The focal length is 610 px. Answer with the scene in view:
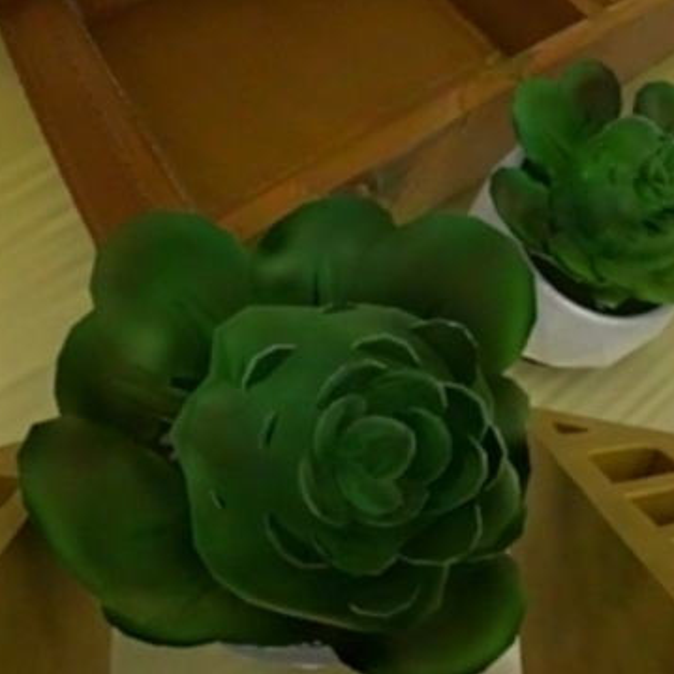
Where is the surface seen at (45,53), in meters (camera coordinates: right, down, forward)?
(-0.077, -0.074, 0.137)

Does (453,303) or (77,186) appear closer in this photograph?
(453,303)

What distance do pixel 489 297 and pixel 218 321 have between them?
3.2 centimetres

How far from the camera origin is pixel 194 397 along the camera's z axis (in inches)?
2.50

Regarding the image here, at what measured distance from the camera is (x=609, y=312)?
12.6cm

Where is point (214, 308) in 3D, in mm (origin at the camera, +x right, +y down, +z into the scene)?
(-14, -3, 72)

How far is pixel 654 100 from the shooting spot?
4.84 inches

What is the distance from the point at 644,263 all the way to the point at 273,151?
111 mm

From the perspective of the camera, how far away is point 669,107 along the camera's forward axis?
12.2 centimetres

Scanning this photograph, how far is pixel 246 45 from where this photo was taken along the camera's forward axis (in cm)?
18.5

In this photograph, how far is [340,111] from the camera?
0.179 metres

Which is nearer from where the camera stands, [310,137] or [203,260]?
[203,260]

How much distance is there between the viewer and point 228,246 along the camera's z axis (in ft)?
0.233

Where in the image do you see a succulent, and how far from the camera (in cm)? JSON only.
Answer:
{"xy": [342, 408], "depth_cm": 4.8}

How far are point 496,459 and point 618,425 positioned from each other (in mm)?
38

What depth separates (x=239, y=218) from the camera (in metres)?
0.126

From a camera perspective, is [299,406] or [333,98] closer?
[299,406]

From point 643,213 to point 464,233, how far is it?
62 millimetres
